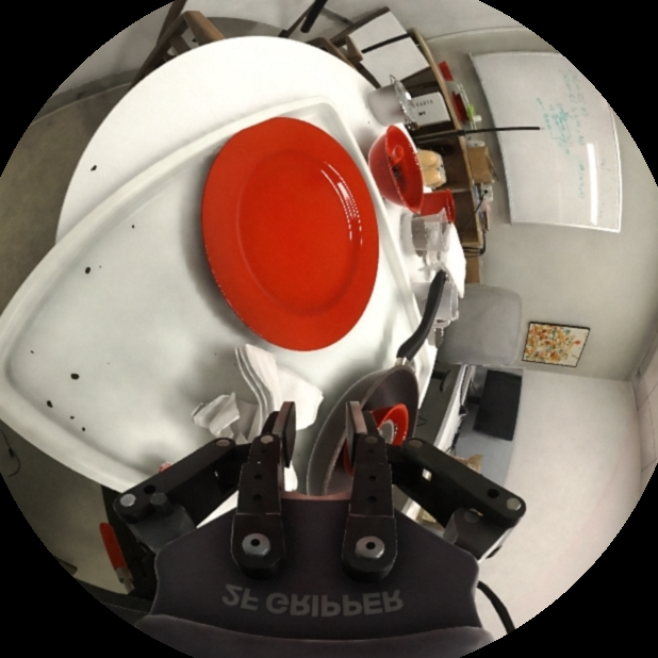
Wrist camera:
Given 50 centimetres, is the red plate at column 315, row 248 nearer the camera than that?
yes
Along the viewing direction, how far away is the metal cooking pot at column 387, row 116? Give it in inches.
13.5 inches
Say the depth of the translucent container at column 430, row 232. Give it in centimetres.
42.1 centimetres
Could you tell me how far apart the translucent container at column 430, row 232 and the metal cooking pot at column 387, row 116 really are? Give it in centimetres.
25.2 centimetres
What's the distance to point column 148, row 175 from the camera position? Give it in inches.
4.3 inches
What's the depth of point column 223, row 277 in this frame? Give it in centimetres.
16.9 centimetres
